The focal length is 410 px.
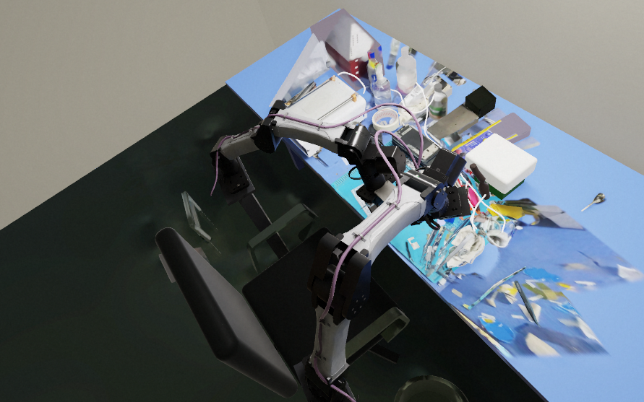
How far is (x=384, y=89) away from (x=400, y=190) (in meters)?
0.75

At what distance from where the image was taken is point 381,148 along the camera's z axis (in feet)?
3.35

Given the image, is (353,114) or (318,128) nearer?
(318,128)

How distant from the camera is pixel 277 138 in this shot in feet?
3.65

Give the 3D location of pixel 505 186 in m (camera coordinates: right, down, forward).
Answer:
(0.477, -0.037, 1.078)

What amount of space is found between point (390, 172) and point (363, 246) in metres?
0.40

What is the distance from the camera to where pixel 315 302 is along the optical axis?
0.72 metres

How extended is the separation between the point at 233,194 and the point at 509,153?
0.86m

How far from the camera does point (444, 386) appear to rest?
1361 mm

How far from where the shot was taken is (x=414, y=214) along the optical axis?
0.75 m

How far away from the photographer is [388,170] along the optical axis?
1.02m

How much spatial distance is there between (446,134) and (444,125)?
0.124 feet

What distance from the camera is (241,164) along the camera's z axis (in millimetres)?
1467

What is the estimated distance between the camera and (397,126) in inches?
55.23

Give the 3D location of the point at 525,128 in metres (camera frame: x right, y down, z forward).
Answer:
(0.611, -0.219, 1.248)

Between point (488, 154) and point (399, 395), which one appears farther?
point (399, 395)

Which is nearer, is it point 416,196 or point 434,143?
point 416,196
